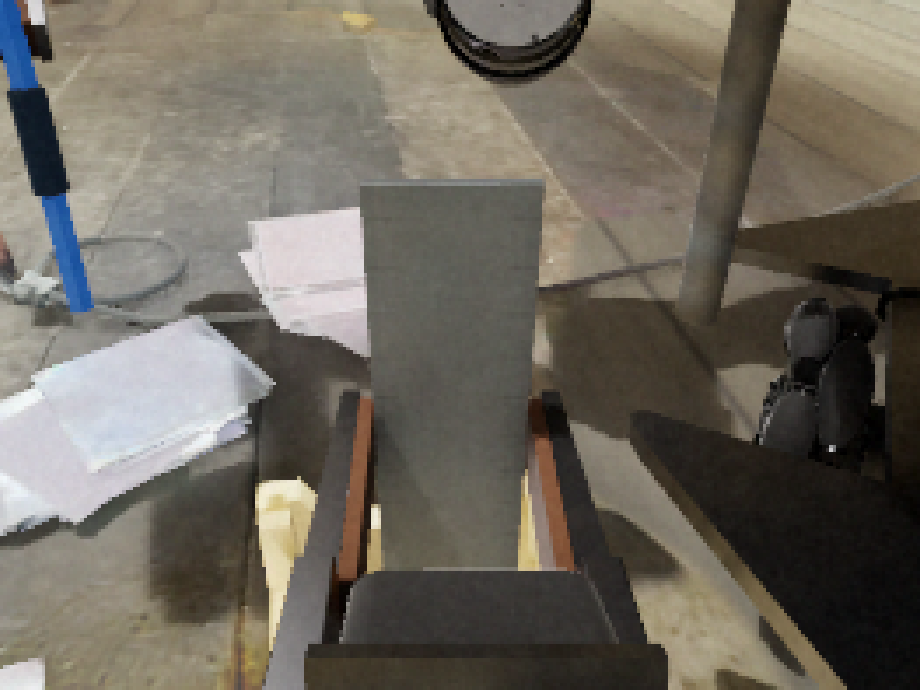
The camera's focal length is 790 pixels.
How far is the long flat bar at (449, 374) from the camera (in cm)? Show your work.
True span ≈ 3.2 cm
Opposite edges: (371, 374), (531, 374)
Span in the image = 531 - 371 = 160 px
Distance = focal length * true span / span in the image = 790 * 3.2 / 160 = 15.8 cm
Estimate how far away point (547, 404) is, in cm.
15.9
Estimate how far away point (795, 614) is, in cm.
23.4
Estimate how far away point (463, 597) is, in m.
0.070
